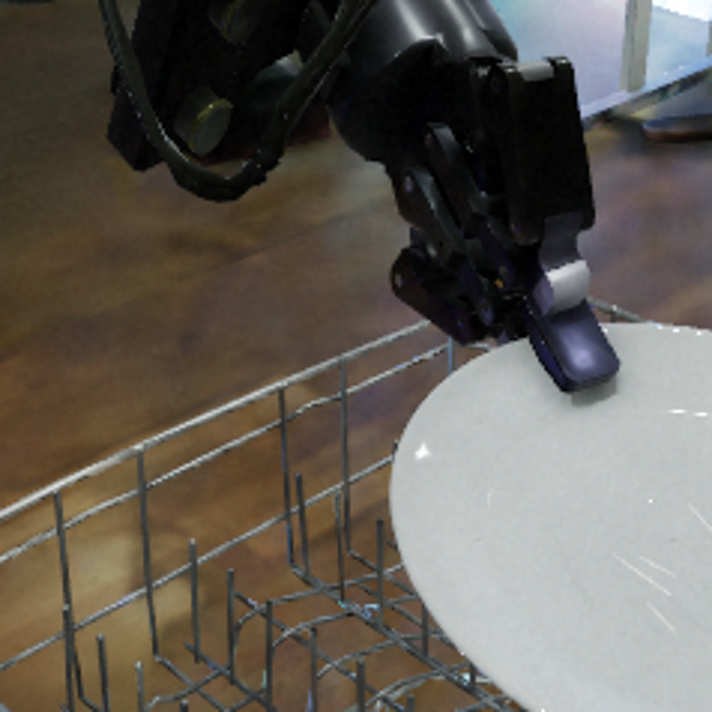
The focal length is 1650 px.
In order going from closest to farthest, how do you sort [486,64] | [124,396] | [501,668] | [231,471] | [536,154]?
[501,668]
[536,154]
[486,64]
[231,471]
[124,396]

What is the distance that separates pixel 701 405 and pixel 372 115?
15.6 centimetres

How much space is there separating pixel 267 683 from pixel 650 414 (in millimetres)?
527

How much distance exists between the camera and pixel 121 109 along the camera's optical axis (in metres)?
0.612

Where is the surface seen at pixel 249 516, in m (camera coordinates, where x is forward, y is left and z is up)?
(2.208, 0.139, -0.210)

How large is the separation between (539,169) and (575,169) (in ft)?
0.045

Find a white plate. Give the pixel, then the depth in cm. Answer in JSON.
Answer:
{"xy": [707, 599], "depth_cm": 48.2}

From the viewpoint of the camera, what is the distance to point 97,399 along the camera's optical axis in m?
2.457

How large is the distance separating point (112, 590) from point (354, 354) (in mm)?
1043

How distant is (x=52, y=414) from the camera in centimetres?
242.2

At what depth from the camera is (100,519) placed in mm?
2202

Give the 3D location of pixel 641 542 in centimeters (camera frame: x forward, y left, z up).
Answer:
(49.8, -8.6, -5.6)

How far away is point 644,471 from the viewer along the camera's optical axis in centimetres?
52.5

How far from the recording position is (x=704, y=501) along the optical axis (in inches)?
20.35

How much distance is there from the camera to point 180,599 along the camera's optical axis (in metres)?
2.058

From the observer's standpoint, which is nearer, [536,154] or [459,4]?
[536,154]

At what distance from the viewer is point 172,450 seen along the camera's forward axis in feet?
7.683

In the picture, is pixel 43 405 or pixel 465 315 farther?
pixel 43 405
